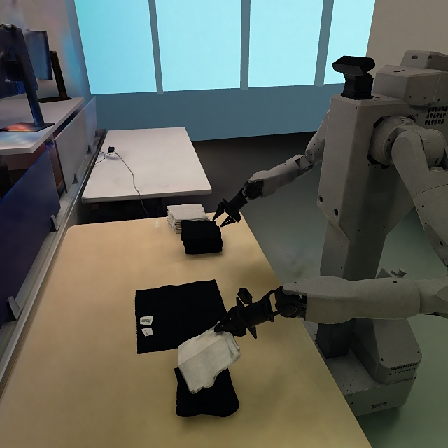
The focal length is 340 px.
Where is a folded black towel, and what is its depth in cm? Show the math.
Position in the image: (192, 232)
Edge pixels: (181, 230), (217, 230)
Span in pixels = 217 − 181 = 36 px
True span ≈ 16.4 cm
Depth = focal length × true span ÷ span in pixels = 340 × 16.4 ÷ 36 = 154.9 cm
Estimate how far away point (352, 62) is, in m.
1.050
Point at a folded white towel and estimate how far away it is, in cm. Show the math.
Position in the image: (223, 347)
Edge pixels: (181, 372), (237, 343)
Span in pixels = √((237 − 181)² + (372 − 343)²) = 63 px
True span ≈ 16.6 cm
Depth = focal length × true span ÷ span in pixels = 340 × 16.6 ÷ 63 = 89.6 cm
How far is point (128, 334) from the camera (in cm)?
113.4
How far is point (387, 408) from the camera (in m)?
1.613
